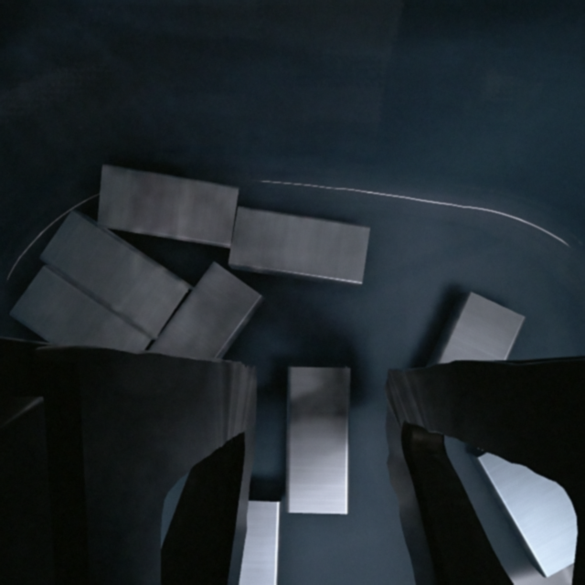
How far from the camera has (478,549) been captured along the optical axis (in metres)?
0.063

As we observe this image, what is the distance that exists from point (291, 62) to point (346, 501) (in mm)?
82

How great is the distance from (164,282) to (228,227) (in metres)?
0.018

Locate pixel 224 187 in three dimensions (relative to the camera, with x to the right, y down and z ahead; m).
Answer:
(-0.014, -0.022, 0.096)

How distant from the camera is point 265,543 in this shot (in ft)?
0.303

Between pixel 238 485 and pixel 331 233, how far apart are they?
52 mm

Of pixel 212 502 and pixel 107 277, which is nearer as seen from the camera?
pixel 212 502

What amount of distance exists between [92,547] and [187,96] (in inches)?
3.18

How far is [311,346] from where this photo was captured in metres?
0.102

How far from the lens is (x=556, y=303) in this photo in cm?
10.2

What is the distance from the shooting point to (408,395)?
0.238 feet

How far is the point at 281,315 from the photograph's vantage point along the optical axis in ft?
0.337

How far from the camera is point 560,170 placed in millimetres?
89

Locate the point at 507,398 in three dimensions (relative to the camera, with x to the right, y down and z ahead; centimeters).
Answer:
(1.9, 1.0, 4.2)

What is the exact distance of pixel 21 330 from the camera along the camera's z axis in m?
0.103

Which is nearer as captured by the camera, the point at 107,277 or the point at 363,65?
the point at 363,65
